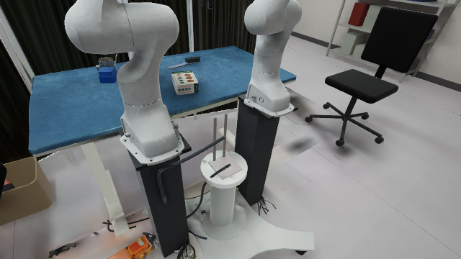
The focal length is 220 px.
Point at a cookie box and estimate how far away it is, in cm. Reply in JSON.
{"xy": [186, 86], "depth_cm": 97.6}
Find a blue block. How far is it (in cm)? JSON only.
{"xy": [109, 72], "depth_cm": 101.3}
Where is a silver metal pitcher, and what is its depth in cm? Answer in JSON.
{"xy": [110, 62], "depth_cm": 107.0}
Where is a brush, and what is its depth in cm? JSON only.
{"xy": [187, 60], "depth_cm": 125.1}
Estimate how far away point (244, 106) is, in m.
0.997
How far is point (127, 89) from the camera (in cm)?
59.5
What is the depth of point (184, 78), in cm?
102.1
